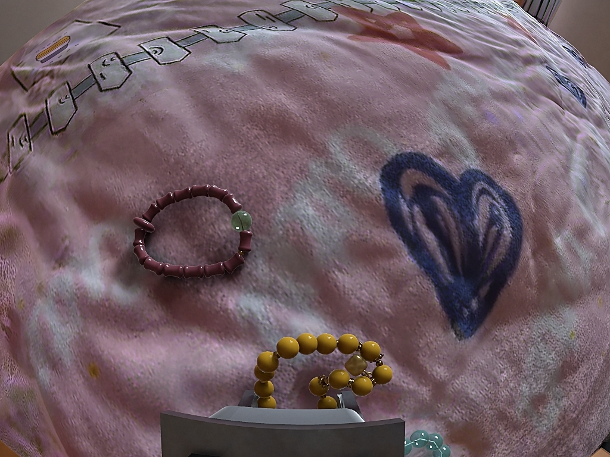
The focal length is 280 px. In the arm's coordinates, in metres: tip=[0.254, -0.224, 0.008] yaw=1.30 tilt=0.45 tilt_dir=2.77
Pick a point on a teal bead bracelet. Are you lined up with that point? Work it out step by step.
Teal bead bracelet: at (422, 436)
Where the gripper would land: (297, 400)
Error right in the image ≈ 0.067 m
Error up in the image ≈ -0.028 m
Image right, in the arm's axes = (cos(yaw), sin(yaw)) = (cos(1.30), sin(1.30)) = (0.267, 0.964)
Image up, in the arm's axes = (-sin(yaw), cos(yaw)) = (-0.964, 0.267)
Move = error right × image right + error up × image up = 0.067 × (0.267, 0.964) + (-0.028) × (-0.964, 0.267) = (0.045, 0.057) m
Goal = tip + move = (0.254, -0.224) + (0.045, 0.057) = (0.299, -0.167) m
Length of the move = √(0.045² + 0.057²) = 0.073 m
Lined up (within 0.02 m)? 0.073 ≥ 0.02, so no
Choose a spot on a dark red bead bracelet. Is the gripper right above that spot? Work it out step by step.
Dark red bead bracelet: at (243, 224)
Where the gripper would land: (297, 400)
Error right in the image ≈ -0.029 m
Error up in the image ≈ 0.089 m
Image right, in the arm's axes = (cos(yaw), sin(yaw)) = (cos(1.30), sin(1.30)) = (0.267, 0.964)
Image up, in the arm's axes = (-sin(yaw), cos(yaw)) = (-0.964, 0.267)
Move = error right × image right + error up × image up = -0.029 × (0.267, 0.964) + 0.089 × (-0.964, 0.267) = (-0.094, -0.004) m
Goal = tip + move = (0.254, -0.224) + (-0.094, -0.004) = (0.160, -0.228) m
Length of the move = √((-0.094)² + (-0.004)²) = 0.094 m
Lined up (within 0.02 m)? 0.094 ≥ 0.02, so no
